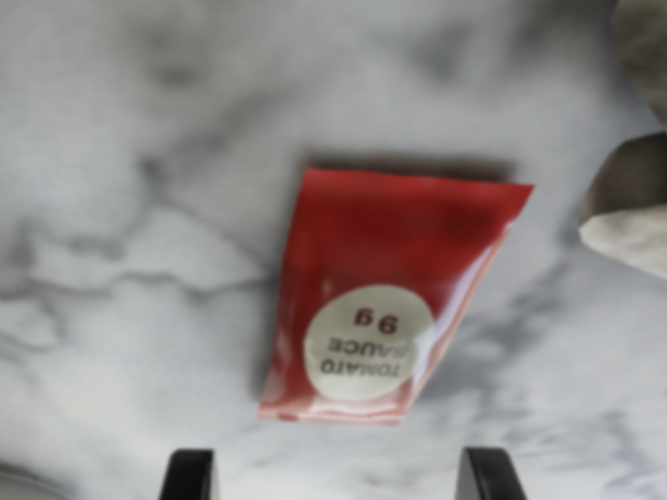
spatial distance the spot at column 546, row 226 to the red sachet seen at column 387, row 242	0.9 inches
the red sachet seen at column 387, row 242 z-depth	3.3 inches
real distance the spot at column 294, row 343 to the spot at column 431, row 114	1.7 inches
